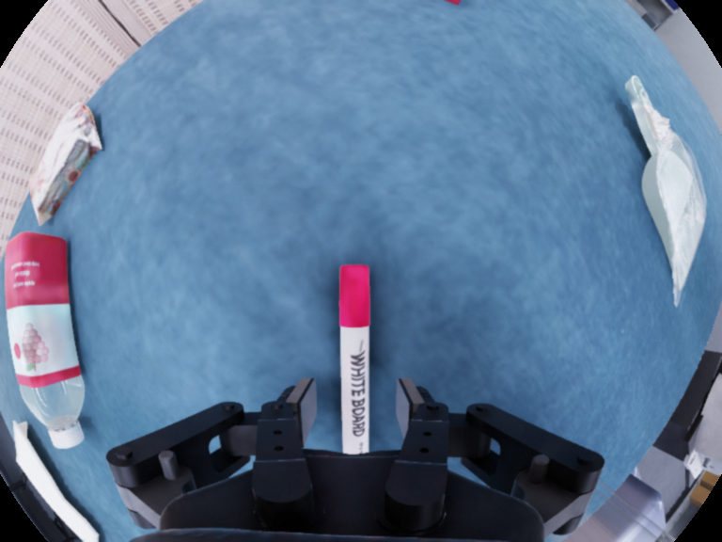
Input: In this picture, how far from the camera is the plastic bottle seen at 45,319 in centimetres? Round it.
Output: 13
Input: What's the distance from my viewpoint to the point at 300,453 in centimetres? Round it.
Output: 6
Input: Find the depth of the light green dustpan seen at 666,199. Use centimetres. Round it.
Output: 14
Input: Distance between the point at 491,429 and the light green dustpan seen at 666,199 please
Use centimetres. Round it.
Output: 26
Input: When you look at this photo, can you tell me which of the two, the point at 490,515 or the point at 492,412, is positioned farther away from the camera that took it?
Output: point at 492,412
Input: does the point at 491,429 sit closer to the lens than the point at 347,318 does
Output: yes
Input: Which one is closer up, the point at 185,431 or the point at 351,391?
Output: point at 185,431
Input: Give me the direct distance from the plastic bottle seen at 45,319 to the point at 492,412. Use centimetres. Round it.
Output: 31
